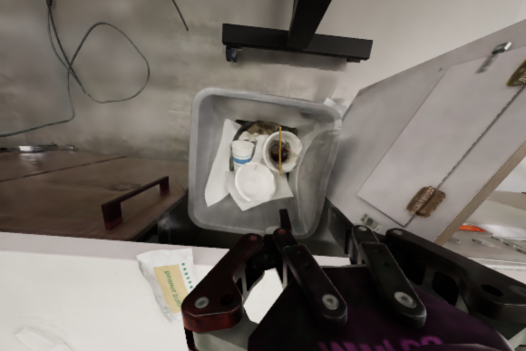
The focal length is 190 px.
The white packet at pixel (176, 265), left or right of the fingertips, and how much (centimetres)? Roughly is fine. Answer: left 14
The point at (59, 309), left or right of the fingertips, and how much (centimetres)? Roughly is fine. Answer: left 31
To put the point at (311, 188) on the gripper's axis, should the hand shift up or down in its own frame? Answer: down
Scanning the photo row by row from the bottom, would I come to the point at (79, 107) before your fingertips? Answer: no
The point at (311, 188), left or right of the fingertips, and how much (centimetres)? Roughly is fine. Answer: right 10
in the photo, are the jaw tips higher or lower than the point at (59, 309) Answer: higher
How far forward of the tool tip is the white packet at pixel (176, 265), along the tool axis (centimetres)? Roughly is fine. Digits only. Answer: 4
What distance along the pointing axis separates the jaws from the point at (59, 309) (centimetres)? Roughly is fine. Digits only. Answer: 5
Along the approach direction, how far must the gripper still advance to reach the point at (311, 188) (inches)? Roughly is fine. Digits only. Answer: 16
